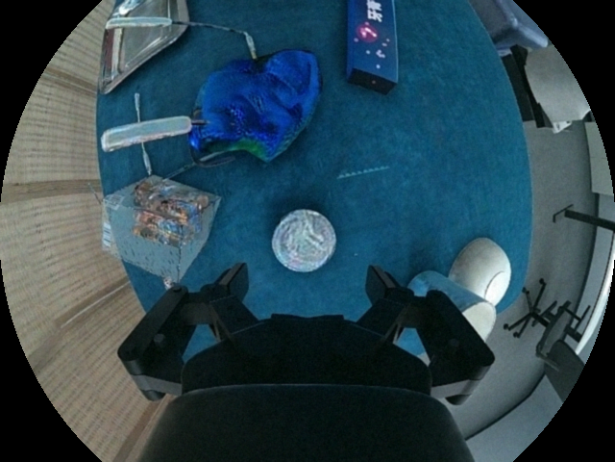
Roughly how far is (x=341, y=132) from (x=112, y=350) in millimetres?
995

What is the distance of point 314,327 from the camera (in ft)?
0.252

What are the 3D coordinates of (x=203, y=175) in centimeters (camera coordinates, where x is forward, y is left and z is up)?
(22.2, 12.2, 6.5)

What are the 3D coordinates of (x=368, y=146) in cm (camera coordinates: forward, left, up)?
(21.5, -6.7, 9.3)

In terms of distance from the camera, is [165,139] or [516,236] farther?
[516,236]

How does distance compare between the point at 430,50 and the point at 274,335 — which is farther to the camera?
the point at 430,50

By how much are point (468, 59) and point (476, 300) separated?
1.101ft

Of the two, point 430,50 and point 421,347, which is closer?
point 430,50

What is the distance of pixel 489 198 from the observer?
8.88 inches

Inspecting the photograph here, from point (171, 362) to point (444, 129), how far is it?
1.052ft

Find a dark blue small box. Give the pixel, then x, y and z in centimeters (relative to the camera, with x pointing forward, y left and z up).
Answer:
(363,48), at (15.6, -5.8, 18.7)

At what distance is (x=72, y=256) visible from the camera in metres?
0.485

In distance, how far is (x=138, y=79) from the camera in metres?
0.186

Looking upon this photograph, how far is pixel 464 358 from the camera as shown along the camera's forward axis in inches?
2.04

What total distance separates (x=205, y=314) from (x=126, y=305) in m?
1.050

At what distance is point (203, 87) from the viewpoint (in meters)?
0.171

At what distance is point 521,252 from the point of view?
0.245 meters

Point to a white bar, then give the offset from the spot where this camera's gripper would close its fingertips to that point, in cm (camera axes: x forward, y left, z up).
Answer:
(170, 125), offset (-3.1, 10.1, 10.9)

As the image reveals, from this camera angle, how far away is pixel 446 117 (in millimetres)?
204
